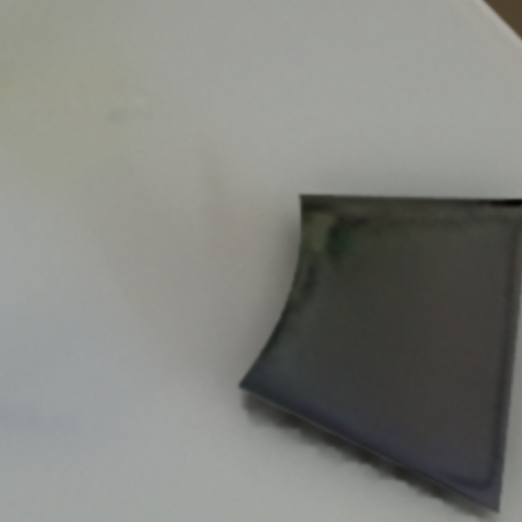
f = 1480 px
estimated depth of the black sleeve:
20 cm
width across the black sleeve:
4 cm
